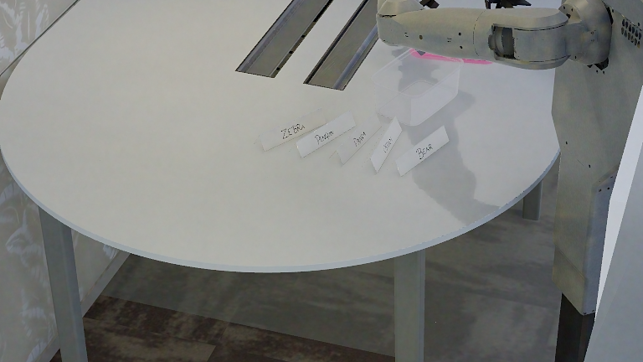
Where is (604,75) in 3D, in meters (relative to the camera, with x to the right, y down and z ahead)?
(0.613, -0.227, 3.106)

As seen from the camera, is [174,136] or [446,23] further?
[174,136]

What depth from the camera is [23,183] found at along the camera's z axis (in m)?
3.48

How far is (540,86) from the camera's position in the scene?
381.5cm

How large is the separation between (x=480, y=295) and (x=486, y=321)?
13.1 cm

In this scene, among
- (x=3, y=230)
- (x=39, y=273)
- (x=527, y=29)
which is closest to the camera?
(x=527, y=29)

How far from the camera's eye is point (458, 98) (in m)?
3.77

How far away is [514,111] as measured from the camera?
3715 millimetres

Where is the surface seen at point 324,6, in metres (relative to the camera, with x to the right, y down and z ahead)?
(0.009, -0.511, 4.201)

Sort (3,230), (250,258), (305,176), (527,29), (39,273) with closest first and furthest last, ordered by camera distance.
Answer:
(527,29) < (250,258) < (305,176) < (3,230) < (39,273)

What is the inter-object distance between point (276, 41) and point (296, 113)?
0.38 metres

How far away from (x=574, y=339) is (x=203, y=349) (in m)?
1.38

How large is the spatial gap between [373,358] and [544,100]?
114.3 centimetres

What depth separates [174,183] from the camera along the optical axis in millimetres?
3473

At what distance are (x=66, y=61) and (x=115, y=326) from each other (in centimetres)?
105.0

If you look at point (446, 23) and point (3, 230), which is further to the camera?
point (3, 230)

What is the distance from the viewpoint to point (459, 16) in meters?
3.17

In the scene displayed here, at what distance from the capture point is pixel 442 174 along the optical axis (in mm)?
3487

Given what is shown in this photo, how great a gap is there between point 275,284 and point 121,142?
4.286 ft

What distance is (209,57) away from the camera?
396.4 cm

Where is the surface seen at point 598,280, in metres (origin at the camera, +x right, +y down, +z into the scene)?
(0.664, 0.238, 3.444)

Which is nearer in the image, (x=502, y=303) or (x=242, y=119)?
(x=242, y=119)

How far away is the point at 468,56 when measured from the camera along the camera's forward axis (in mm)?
3173
